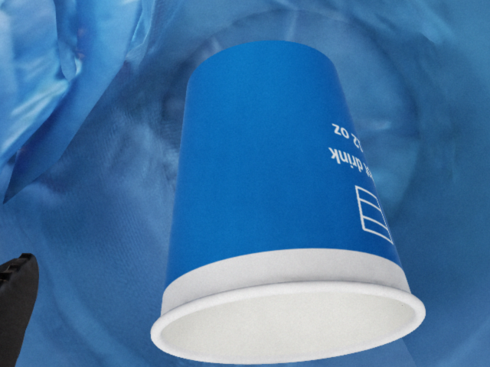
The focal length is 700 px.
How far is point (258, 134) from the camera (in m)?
0.219
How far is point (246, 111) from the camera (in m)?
0.226
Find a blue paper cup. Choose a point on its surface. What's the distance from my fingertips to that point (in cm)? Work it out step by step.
Where the fingertips would meet: at (267, 249), depth: about 13.4 cm
Blue paper cup: at (275, 234), depth: about 19.9 cm
Ahead = object depth - fingertip depth = 19.9 - 13.4 = 6.5 cm
Right of the fingertips: about 0.6 cm
Down from the fingertips: about 0.0 cm
Straight-line distance = sqrt(ahead^2 + right^2 + down^2) = sqrt(6.5^2 + 0.6^2 + 0.0^2) = 6.5 cm
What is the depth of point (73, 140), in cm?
30.3
